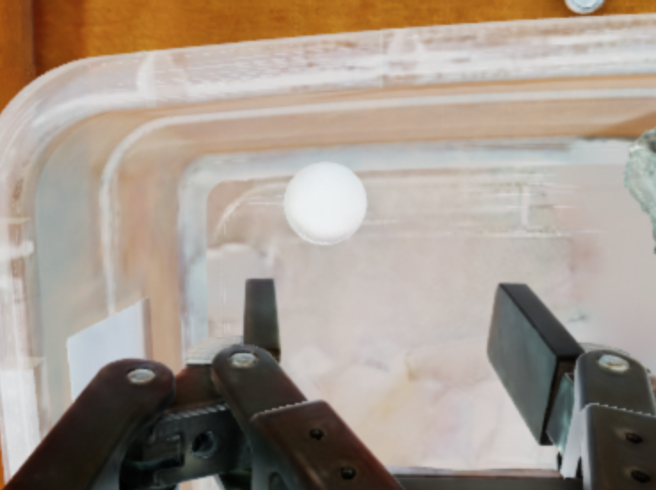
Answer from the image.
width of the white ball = 0.03 m
